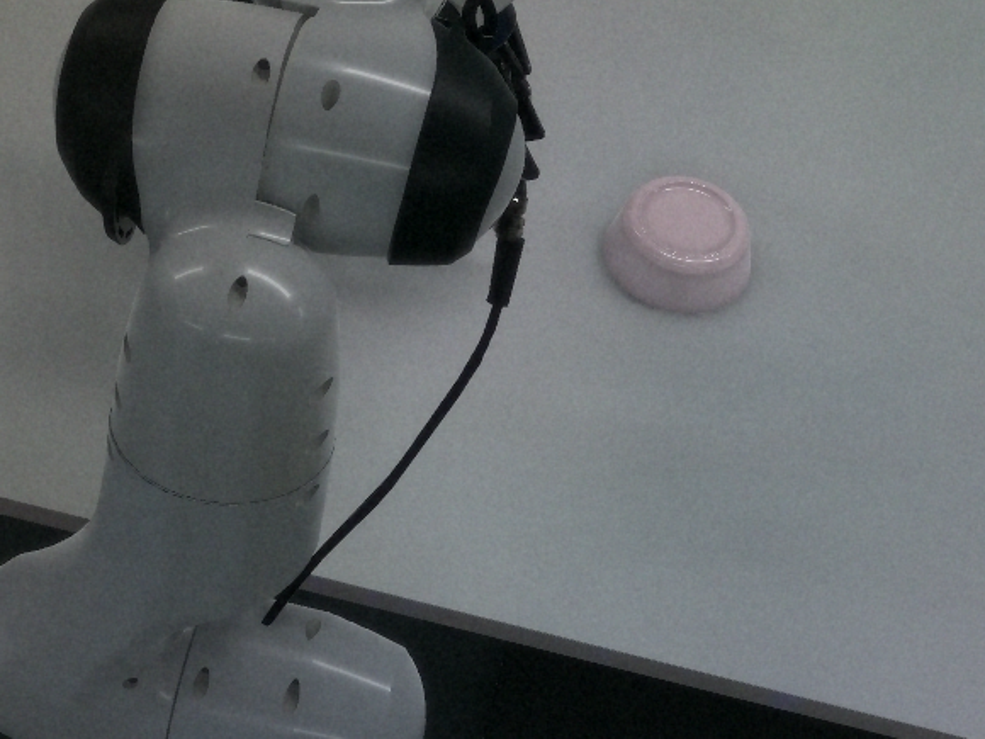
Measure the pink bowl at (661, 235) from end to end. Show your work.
True size ≈ 11.6 cm
Opposite edges: (604, 244), (750, 244)
Apparent size = 750 - 604 = 146 px
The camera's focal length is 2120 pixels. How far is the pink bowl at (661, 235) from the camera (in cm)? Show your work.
Distance = focal length × true size / apparent size = 2120 × 11.6 / 146 = 168.4 cm
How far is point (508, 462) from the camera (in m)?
1.558
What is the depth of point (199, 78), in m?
0.971
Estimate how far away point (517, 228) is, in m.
1.061
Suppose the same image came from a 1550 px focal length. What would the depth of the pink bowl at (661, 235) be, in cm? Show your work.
Distance = focal length × true size / apparent size = 1550 × 11.6 / 146 = 123.2 cm
